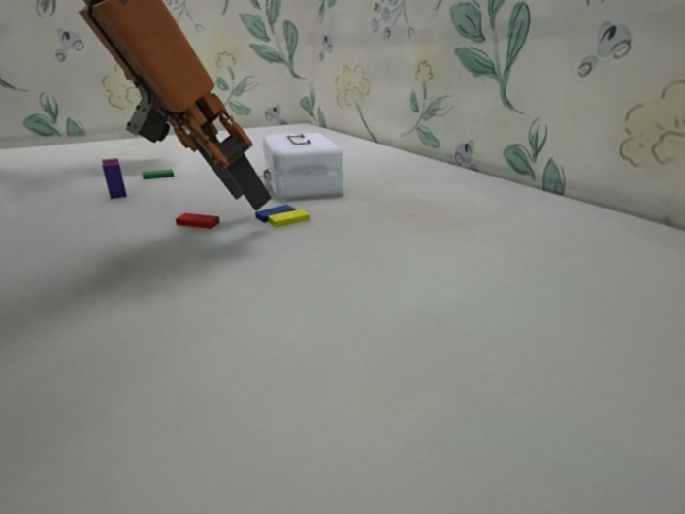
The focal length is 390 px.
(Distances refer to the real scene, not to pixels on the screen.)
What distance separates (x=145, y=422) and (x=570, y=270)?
1.135 feet

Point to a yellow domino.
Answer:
(275, 222)

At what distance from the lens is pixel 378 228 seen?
427 mm

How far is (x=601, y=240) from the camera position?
0.409 metres

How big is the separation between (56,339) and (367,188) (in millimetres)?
400

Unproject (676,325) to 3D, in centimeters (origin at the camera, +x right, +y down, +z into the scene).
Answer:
(23.5, 4.8, 28.4)

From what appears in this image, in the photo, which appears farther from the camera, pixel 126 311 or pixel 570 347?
pixel 126 311

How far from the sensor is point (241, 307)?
0.290 meters

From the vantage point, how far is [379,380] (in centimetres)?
22.9

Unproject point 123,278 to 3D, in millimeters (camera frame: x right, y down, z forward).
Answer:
(-181, 18, 322)

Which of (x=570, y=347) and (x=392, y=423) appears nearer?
(x=392, y=423)

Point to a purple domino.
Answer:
(111, 171)

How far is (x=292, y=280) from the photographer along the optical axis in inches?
12.82

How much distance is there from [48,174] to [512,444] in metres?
0.695

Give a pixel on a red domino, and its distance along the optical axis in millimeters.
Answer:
(181,220), 419 millimeters

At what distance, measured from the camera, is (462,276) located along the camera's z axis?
33.8 centimetres

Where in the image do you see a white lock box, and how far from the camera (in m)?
(291, 168), 0.485 m

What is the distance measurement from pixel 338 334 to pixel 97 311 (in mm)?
175

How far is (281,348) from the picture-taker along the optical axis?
0.251 m

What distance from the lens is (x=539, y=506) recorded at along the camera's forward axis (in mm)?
168

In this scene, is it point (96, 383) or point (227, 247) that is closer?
point (96, 383)
